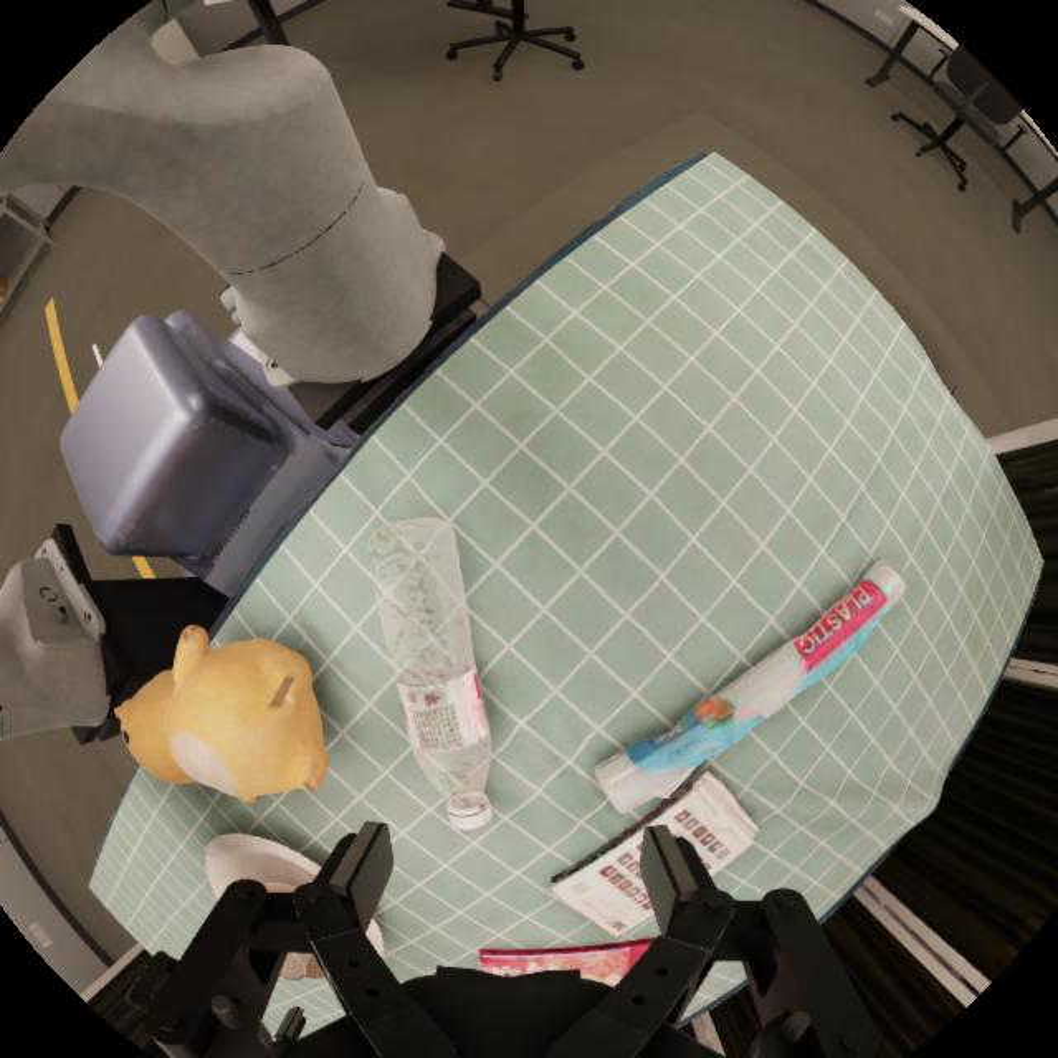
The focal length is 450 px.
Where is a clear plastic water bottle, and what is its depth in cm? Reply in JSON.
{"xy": [453, 764], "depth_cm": 25.9}
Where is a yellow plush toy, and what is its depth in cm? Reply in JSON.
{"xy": [190, 716], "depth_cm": 21.1}
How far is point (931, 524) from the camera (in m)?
0.321
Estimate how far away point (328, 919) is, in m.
0.070
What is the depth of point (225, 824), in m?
0.308
